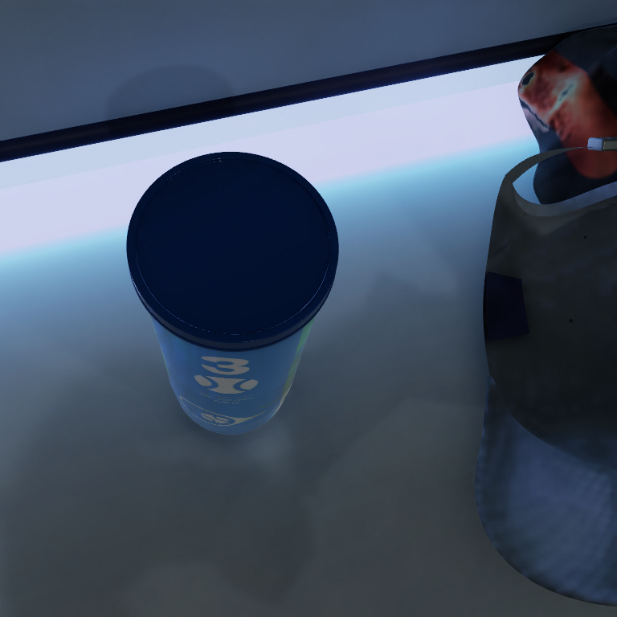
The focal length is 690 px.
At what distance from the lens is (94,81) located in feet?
1.368

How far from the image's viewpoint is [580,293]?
486mm

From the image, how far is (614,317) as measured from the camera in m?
0.479

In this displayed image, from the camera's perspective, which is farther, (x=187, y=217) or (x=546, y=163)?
(x=546, y=163)

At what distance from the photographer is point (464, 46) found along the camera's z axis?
1.640 ft

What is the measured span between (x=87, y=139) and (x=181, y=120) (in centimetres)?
6.3

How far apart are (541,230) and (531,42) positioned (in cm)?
14.9

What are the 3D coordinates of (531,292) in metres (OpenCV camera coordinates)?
(0.158, -0.012, 0.488)

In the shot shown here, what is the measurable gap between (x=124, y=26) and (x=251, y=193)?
185 millimetres

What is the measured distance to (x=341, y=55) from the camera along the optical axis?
1.528ft

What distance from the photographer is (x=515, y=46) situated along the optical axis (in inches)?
20.22

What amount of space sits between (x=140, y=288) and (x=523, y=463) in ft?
0.831

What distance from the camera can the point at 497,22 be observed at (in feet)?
1.598

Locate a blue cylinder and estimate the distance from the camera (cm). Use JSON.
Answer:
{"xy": [283, 264], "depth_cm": 25.5}

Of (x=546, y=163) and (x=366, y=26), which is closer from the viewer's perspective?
(x=366, y=26)

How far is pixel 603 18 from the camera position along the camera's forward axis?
522 millimetres

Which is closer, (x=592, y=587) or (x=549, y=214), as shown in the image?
(x=592, y=587)

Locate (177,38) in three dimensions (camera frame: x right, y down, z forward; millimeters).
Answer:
(-77, -159, 407)
